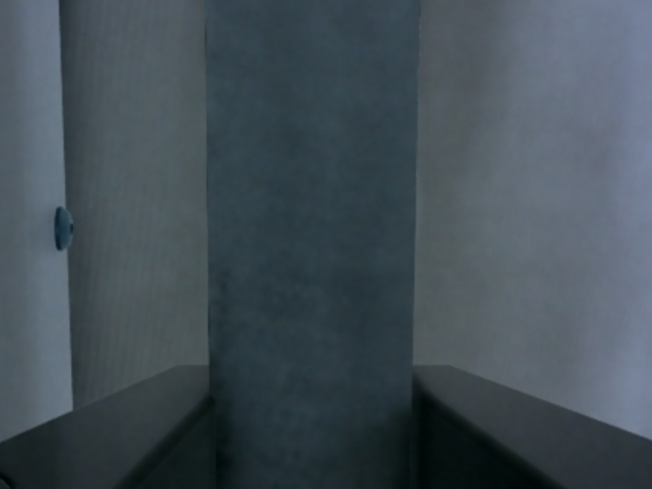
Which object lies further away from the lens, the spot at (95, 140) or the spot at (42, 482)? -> the spot at (95, 140)
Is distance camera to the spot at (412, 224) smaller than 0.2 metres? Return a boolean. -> true
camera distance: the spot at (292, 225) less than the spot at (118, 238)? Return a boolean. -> true
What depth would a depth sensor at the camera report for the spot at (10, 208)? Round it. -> 0.12 metres
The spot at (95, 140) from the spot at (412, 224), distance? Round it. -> 0.09 metres
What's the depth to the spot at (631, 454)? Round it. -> 0.07 metres
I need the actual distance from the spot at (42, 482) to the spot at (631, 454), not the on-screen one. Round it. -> 0.03 metres
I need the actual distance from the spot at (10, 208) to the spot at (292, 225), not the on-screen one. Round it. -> 0.05 metres
